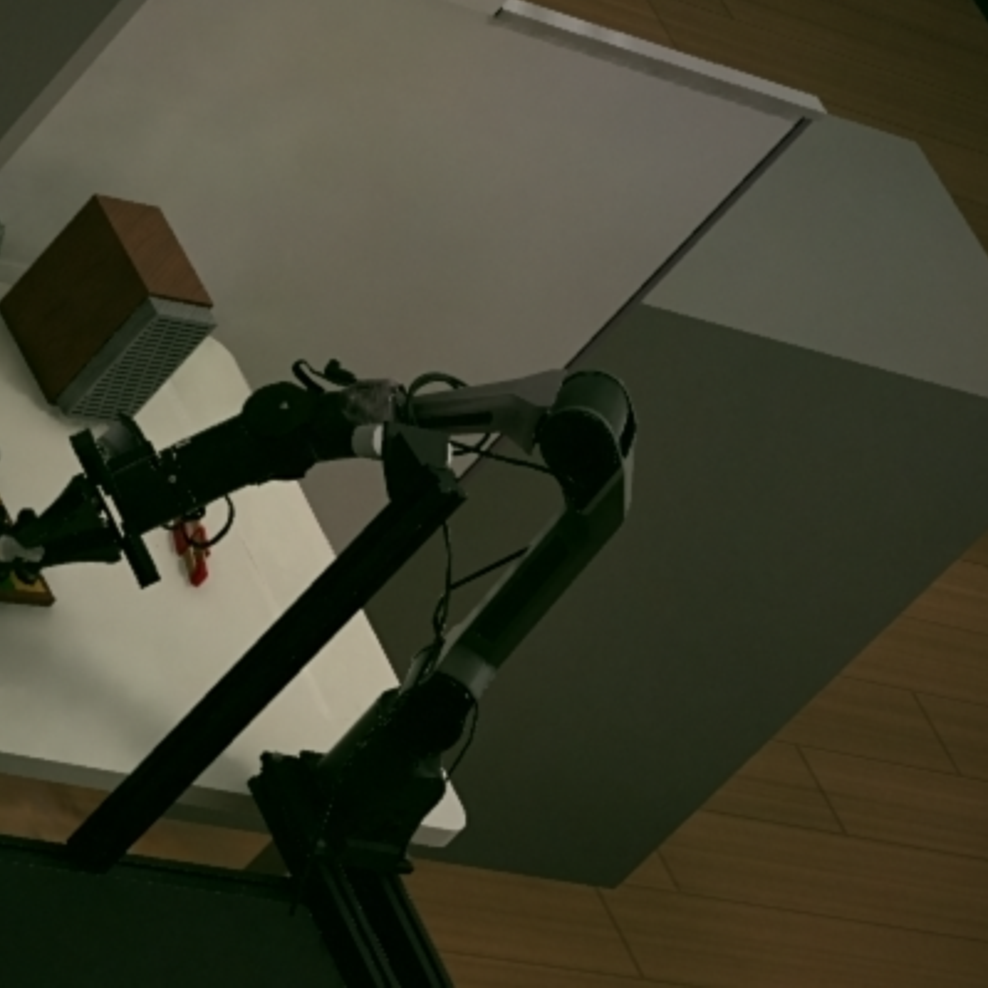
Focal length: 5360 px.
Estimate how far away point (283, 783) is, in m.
4.517
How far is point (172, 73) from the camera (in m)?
4.806
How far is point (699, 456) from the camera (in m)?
5.757
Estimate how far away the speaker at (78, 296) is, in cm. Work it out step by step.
Real size: about 17.4 cm
Opposite edges: (12, 339), (175, 236)
Size in the image = sqrt((175 - 12)^2 + (339 - 236)^2) = 193 px
Depth = focal length * real size / size in the image = 5360 * 17.4 / 193 = 483.2 cm
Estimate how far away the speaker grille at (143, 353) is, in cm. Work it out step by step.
Real size: about 14.6 cm
Opposite edges: (84, 420), (188, 304)
Size in the image = sqrt((188 - 84)^2 + (420 - 304)^2) = 156 px
Depth = focal length * real size / size in the image = 5360 * 14.6 / 156 = 501.6 cm
